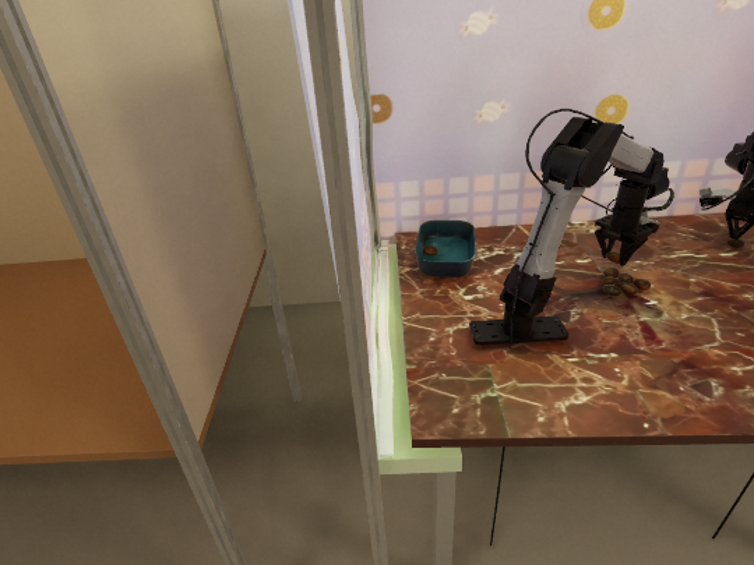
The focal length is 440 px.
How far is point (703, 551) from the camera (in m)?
1.22
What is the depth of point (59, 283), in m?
1.39
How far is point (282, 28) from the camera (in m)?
1.73
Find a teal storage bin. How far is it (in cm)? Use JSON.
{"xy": [460, 233], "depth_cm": 137.7}
